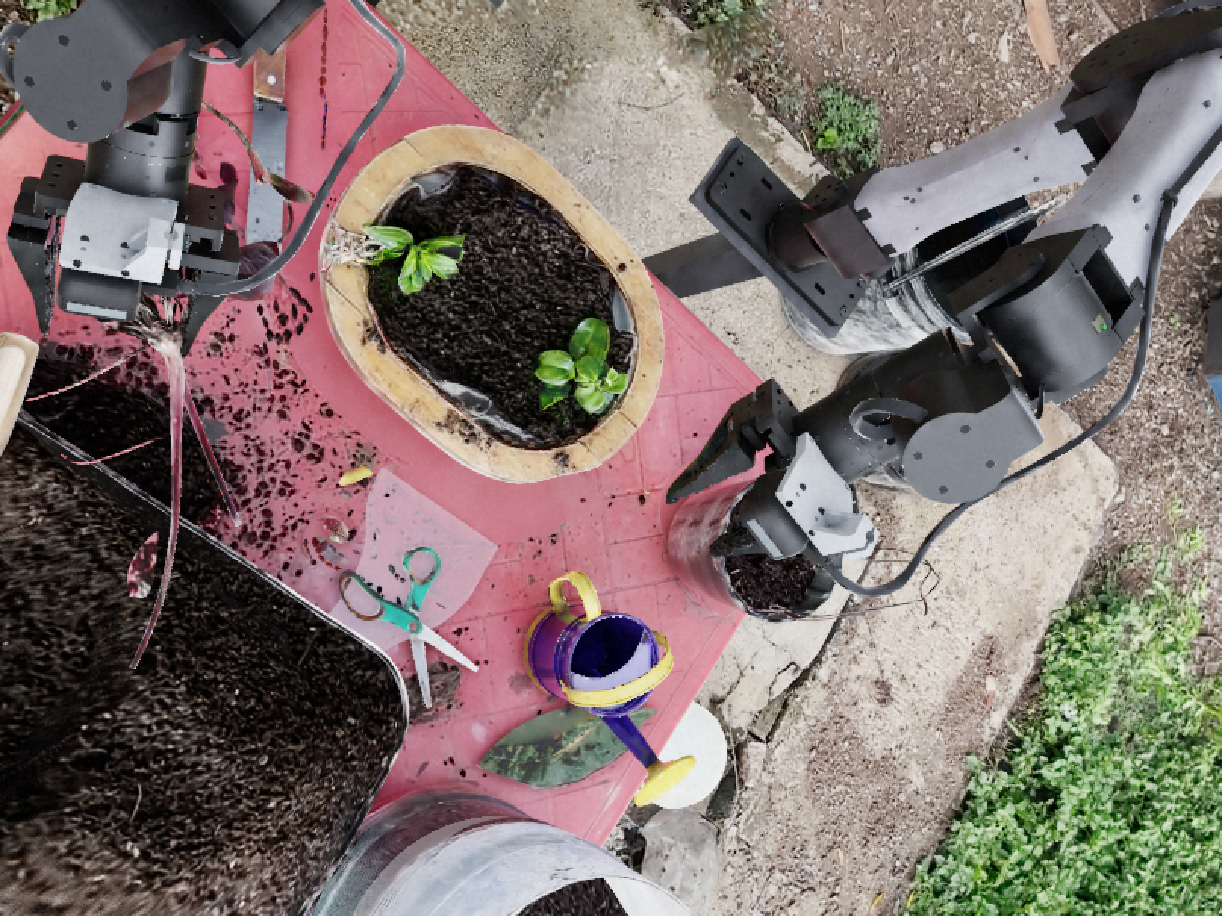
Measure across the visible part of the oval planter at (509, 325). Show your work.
Actual size: about 30.8 cm
Edges: (357, 173), (625, 441)
Apparent size = sqrt((625 - 357)^2 + (441 - 173)^2) = 379 px
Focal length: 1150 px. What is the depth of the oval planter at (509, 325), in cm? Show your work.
Depth = focal length * actual size / apparent size = 1150 * 30.8 / 379 = 93.5 cm
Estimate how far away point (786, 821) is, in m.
2.04
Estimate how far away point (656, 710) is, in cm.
109.3
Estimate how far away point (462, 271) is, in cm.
92.3
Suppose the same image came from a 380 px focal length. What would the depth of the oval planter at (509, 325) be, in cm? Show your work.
Depth = focal length * actual size / apparent size = 380 * 30.8 / 379 = 30.9 cm
